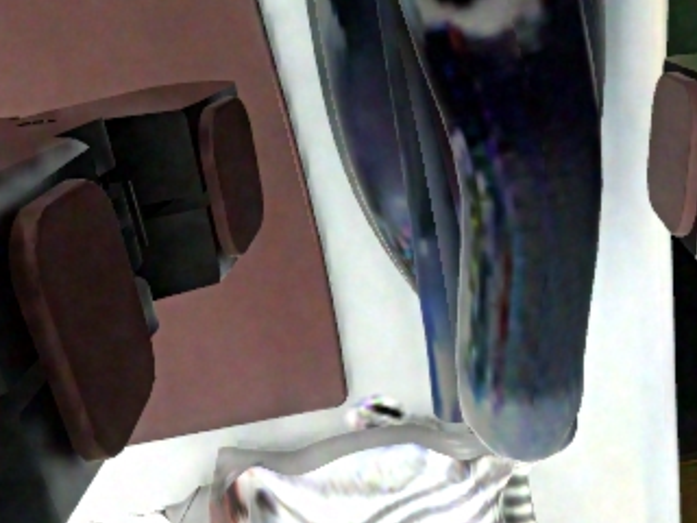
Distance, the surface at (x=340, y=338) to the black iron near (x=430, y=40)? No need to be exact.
17 cm

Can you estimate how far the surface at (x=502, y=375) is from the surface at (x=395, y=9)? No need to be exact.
9 cm

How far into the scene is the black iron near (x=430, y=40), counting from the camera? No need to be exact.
11 cm

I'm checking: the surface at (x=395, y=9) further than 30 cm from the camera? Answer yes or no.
No

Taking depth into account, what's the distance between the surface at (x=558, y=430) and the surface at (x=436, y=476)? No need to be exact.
14 cm

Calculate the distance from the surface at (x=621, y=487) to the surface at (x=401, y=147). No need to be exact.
24 cm

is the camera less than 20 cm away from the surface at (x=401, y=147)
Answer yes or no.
Yes

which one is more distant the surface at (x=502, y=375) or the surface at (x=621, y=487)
The surface at (x=621, y=487)

